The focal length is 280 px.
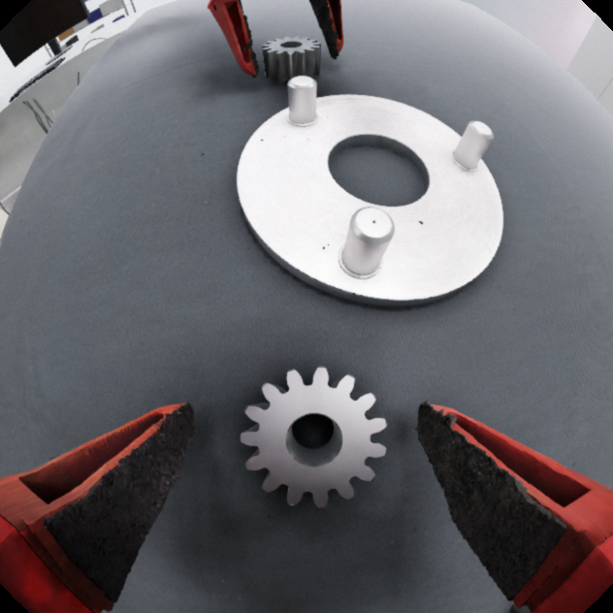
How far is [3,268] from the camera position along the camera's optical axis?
120mm

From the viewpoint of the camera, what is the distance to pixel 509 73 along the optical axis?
0.196 m

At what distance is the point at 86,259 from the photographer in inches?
4.68

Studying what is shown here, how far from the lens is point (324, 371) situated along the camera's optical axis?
0.078m

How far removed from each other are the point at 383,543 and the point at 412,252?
4.68 inches

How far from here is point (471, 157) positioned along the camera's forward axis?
0.380 ft

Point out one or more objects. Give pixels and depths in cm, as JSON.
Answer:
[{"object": "silver carrier plate", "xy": [311, 231], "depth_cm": 11.1}, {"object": "silver gear", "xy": [289, 405], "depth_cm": 7.5}]

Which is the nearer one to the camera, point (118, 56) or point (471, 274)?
point (471, 274)

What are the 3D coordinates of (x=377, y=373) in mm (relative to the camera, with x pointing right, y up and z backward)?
(27, -25, -103)

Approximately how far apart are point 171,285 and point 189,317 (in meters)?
0.018

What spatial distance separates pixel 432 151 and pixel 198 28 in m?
0.357

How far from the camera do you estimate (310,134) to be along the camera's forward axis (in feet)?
0.425

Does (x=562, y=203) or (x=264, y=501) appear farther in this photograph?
(x=562, y=203)

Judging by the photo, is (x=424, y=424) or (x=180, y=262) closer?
(x=424, y=424)

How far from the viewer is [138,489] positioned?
0.042 m

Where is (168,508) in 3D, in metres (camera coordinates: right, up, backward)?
(-0.056, -0.082, -0.085)

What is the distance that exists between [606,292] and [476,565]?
18.0 cm

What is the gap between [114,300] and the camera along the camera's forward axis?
11.2cm
